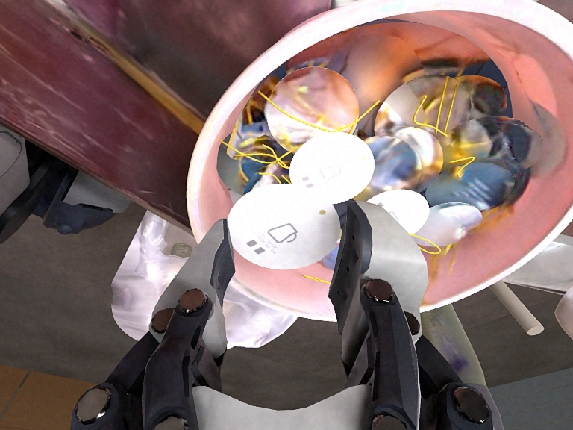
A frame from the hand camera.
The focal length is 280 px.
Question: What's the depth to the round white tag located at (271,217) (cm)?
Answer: approximately 12.3 cm

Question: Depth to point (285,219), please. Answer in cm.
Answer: approximately 12.3 cm

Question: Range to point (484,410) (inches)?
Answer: approximately 2.6 in

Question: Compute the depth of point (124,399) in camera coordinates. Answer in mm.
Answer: approximately 72 mm

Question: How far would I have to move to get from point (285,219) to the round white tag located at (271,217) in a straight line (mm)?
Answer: approximately 6 mm

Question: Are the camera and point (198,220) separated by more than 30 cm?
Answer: no

